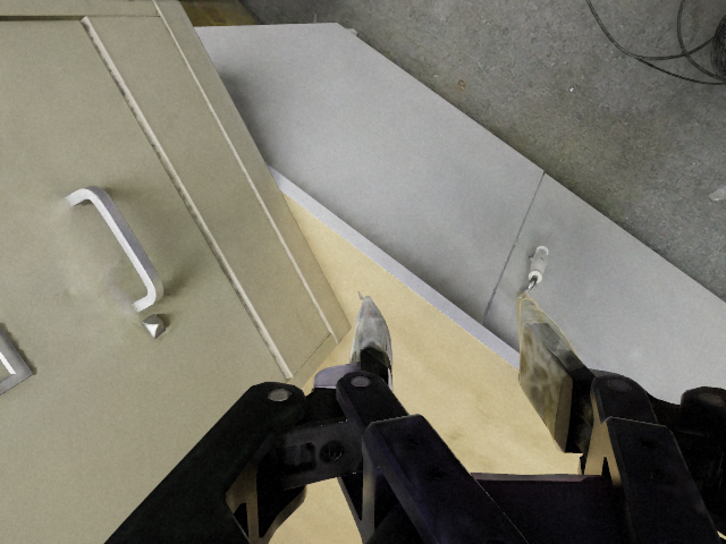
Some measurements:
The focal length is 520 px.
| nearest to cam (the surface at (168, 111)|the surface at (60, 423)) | the surface at (60, 423) |
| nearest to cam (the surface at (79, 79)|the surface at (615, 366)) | the surface at (79, 79) |
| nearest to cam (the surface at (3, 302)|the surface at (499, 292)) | the surface at (3, 302) |
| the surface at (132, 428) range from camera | 35.6 cm |
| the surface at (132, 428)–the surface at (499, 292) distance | 47.3 cm |
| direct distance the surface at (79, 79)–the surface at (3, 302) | 18.7 cm |
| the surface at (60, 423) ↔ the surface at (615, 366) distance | 64.3 cm |
